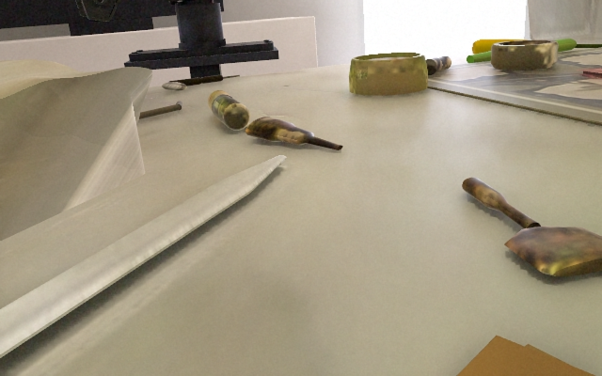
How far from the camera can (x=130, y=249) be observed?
127 mm

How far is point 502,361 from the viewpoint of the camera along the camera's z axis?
8.0 centimetres

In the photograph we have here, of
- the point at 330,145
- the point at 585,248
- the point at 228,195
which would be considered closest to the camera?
the point at 585,248

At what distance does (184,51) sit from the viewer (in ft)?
2.384

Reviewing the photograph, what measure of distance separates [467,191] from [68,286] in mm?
111

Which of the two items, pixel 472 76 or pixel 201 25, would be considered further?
pixel 201 25

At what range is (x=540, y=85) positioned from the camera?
1.060ft

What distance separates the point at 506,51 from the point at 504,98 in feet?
0.366

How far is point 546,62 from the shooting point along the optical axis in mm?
380

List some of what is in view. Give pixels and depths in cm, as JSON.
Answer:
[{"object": "long whitish tapered strip", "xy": [76, 283], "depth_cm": 11.2}, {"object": "green tape roll", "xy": [411, 80], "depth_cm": 33.5}]

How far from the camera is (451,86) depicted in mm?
344

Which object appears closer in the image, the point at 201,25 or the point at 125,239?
the point at 125,239

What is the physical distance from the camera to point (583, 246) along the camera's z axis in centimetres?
11.6

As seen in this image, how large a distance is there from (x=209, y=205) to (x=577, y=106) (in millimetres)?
197

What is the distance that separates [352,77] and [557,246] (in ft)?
0.816

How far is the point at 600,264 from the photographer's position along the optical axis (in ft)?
0.365

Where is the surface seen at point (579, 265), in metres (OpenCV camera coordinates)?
(0.058, 0.016, 0.110)

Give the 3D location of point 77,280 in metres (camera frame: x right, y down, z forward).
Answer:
(-0.048, 0.020, 0.113)
